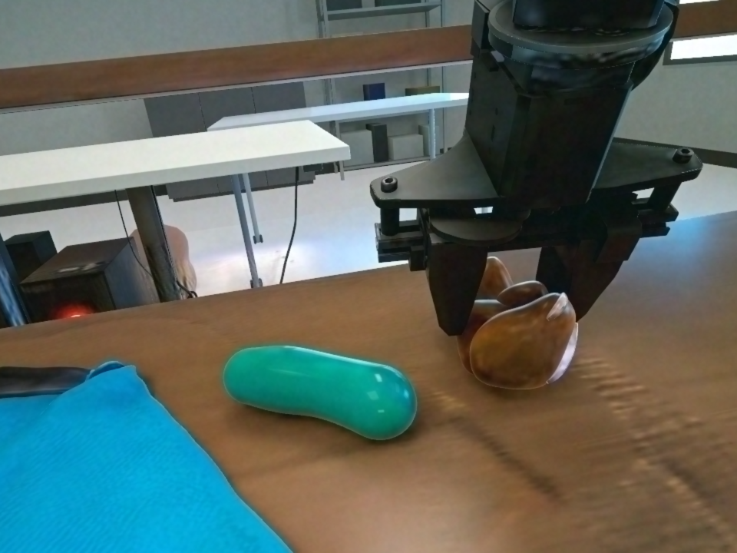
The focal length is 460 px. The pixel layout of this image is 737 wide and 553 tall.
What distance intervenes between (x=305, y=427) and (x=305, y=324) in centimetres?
7.8

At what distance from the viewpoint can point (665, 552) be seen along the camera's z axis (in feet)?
0.377

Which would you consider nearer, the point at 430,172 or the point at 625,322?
the point at 430,172

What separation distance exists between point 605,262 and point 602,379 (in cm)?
5.0

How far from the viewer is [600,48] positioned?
0.098m

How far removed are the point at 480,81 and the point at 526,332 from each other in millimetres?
80

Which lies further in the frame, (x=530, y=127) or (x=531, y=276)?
(x=531, y=276)

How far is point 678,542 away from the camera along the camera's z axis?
0.117 metres

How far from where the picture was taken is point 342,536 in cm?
12.4

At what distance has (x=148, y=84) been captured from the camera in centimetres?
18.7

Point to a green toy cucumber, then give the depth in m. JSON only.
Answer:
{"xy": [352, 394], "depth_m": 0.147}

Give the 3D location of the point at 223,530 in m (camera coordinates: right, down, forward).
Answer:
(-0.040, 0.070, 0.124)

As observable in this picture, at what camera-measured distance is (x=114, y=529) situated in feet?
0.418

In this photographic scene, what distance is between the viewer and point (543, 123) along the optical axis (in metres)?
0.118

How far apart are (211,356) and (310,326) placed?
1.99 inches

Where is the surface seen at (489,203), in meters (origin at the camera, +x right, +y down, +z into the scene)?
(0.036, -0.022, 0.138)

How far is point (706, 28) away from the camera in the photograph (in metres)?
0.228
